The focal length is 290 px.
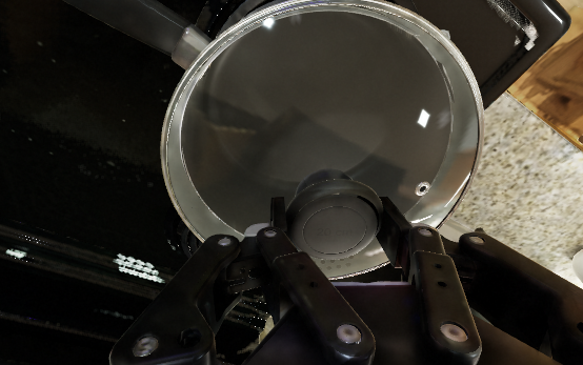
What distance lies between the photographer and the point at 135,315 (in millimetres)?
445

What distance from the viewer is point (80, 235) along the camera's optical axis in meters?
0.409

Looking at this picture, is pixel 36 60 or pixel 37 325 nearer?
pixel 36 60

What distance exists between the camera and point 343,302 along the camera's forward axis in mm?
80

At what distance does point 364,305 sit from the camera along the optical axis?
8.8 cm

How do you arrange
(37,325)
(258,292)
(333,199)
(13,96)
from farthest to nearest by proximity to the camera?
1. (258,292)
2. (37,325)
3. (13,96)
4. (333,199)

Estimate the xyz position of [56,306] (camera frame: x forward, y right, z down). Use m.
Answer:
(0.400, -0.324, 0.171)

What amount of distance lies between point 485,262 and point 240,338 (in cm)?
49.1

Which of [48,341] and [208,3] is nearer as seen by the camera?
[208,3]

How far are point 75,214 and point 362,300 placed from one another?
42.8 centimetres

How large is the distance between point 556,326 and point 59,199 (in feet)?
1.533

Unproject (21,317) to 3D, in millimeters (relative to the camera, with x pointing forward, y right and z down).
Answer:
(374, -349, 174)

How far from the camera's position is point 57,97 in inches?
11.41

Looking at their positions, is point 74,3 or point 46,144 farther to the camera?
point 46,144

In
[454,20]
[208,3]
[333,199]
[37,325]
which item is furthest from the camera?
[37,325]

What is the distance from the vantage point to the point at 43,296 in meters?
0.400

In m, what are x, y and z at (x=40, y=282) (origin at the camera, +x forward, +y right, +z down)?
(0.408, -0.354, 0.141)

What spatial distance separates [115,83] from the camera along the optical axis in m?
0.284

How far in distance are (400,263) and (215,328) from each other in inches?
3.33

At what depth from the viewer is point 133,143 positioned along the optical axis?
1.067ft

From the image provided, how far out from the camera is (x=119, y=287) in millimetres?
444

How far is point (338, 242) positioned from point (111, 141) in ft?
0.956

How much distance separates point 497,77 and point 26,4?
43.2cm
